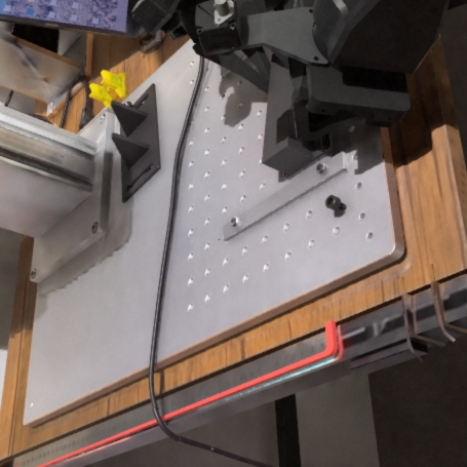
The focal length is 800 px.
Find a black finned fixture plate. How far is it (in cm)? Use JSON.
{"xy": [145, 152], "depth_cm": 85.8}
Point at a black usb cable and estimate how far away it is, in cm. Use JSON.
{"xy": [167, 240], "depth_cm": 76.3}
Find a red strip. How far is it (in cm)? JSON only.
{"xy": [331, 333], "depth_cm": 56.6}
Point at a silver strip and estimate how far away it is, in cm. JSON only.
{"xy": [340, 158], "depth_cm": 59.2}
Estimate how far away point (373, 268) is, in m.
0.547
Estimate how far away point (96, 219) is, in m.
0.892
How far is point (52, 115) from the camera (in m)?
1.166
